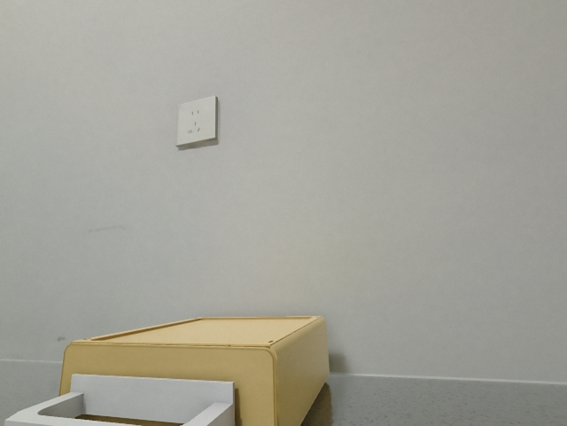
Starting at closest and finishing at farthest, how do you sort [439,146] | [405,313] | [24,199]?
[405,313] < [439,146] < [24,199]

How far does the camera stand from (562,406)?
0.292m

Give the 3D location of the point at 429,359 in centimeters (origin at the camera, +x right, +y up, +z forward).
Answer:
(18.6, -18.7, 39.6)

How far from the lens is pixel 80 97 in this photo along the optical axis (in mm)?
703

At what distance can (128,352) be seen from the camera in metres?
0.253

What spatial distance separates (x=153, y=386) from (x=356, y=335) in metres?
0.279

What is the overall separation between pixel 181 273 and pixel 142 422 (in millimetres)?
306

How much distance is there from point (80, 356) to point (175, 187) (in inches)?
13.77

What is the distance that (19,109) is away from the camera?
29.93 inches

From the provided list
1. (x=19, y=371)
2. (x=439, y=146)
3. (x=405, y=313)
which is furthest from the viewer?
(x=19, y=371)

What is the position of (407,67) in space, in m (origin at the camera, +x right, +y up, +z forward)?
(0.194, 0.228, 0.486)

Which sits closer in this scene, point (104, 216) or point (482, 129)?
point (482, 129)

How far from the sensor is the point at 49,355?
577 millimetres

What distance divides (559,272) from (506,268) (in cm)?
5.4

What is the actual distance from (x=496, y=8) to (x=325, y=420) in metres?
0.594

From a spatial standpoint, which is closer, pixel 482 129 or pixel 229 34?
pixel 482 129

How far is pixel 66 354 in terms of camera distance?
27.0cm

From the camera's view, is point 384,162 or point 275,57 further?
point 275,57

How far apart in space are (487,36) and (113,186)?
0.690 metres

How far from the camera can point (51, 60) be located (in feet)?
2.504

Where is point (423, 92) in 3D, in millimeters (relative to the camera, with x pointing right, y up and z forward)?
(211, 182, 470)

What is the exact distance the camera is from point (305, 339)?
29.8 centimetres

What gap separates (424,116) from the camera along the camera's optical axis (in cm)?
46.2
